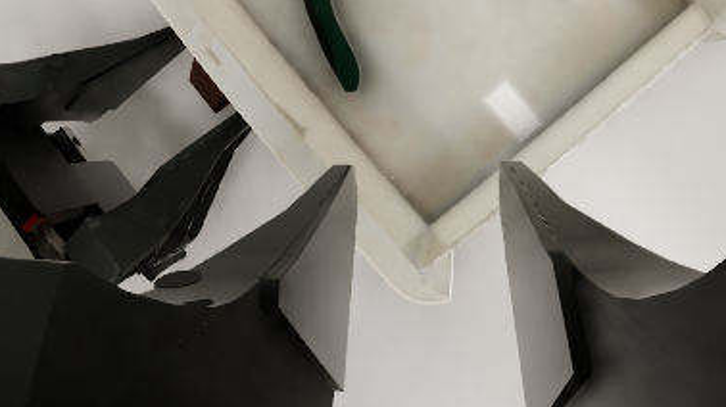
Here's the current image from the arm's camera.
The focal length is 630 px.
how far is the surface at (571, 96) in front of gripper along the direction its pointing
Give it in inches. 4.4 in.
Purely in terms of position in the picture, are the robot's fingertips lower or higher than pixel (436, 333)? Higher.
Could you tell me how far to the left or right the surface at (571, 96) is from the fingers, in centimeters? 7.0 cm to the right.
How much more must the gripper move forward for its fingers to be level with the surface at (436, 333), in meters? 0.028 m.
